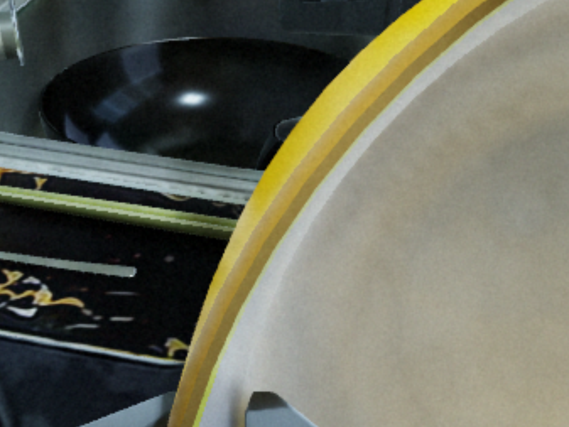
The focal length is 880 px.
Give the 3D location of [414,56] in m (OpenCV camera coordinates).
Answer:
(0.010, -0.012, 0.066)

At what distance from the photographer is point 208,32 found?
38.27 inches

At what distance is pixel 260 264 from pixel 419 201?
0.070 metres

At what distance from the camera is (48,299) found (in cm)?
41.0

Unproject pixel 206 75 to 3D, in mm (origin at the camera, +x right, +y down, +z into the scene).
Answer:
(-79, -141, 893)

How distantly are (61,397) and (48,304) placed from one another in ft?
0.197

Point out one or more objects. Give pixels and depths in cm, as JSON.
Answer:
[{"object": "green chopstick", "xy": [186, 216], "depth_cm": 46.1}, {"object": "metal tap fitting", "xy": [9, 29], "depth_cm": 53.4}]

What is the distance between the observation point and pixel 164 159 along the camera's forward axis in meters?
0.519

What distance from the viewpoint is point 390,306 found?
140mm

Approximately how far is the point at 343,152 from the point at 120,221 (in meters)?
0.404

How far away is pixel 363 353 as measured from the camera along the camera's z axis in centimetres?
14.1

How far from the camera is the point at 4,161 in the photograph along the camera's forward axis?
19.73 inches

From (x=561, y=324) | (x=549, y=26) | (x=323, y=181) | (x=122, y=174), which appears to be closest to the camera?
(x=323, y=181)

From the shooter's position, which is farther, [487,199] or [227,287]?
[487,199]

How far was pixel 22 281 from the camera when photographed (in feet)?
1.377

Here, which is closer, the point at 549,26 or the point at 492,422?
the point at 549,26

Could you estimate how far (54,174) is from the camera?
49.8 cm

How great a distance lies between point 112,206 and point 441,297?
0.346 m
